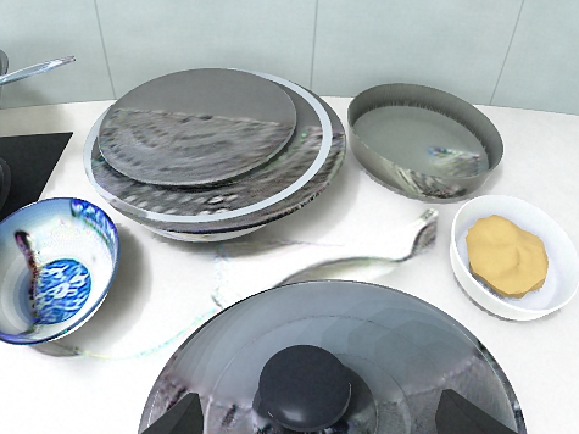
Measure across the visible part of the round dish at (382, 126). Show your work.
Actual span ≈ 19.9 cm
Edge pixels: (347, 116), (497, 165)
Span in pixels = sqrt((497 - 347)^2 + (165 - 116)^2) = 158 px
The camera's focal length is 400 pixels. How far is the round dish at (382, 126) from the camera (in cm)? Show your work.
Distance = focal length * actual span / span in pixels = 400 * 19.9 / 158 = 50.4 cm
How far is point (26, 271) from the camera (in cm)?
32.8
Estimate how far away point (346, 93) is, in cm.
59.0
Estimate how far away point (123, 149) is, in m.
0.368
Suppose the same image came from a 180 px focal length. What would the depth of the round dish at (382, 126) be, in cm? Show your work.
Distance = focal length * actual span / span in pixels = 180 * 19.9 / 158 = 22.7 cm
